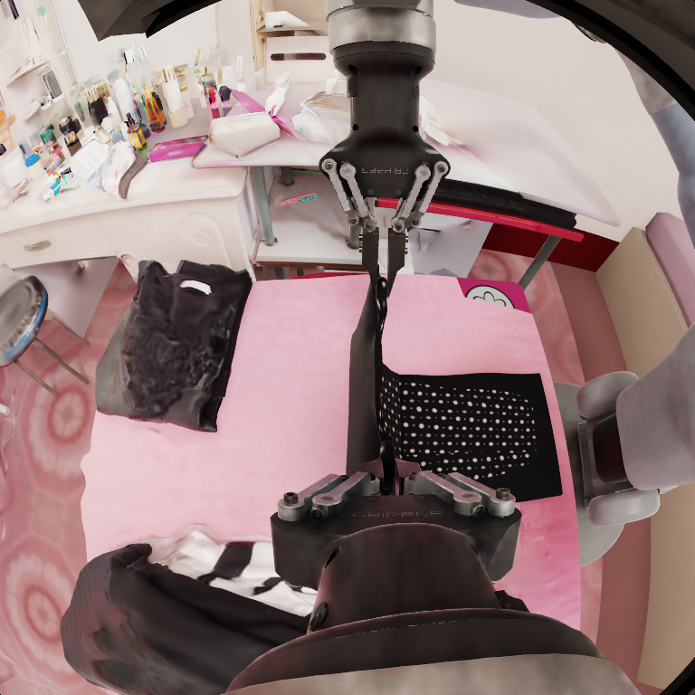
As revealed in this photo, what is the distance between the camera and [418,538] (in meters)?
0.074

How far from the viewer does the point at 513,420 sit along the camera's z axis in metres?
0.502

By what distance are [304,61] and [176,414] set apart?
81.1 cm

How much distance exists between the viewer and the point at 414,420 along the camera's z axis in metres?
0.498

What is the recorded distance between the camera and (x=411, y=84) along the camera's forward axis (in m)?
0.171

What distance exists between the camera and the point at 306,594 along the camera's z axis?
14.12 inches

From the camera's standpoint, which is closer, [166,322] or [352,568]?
[352,568]

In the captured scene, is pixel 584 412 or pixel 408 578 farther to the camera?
pixel 584 412

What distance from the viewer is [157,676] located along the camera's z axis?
21.6 centimetres

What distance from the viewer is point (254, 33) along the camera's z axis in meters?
0.491

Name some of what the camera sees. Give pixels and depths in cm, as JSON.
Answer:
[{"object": "round stool", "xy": [26, 316], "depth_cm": 69.4}, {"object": "folded dark garment", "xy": [179, 332], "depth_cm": 50.0}, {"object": "long red strip", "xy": [493, 218], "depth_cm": 53.9}]

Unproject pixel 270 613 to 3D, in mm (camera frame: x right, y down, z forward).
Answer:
(-91, 313, 306)

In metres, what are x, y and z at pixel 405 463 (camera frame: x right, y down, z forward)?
(0.034, 0.067, 0.185)

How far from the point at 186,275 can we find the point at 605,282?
5.839 ft

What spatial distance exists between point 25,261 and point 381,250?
1.088m

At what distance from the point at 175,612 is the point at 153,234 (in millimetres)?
722

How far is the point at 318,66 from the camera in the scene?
61.4 centimetres

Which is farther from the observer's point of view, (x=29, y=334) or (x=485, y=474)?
(x=29, y=334)
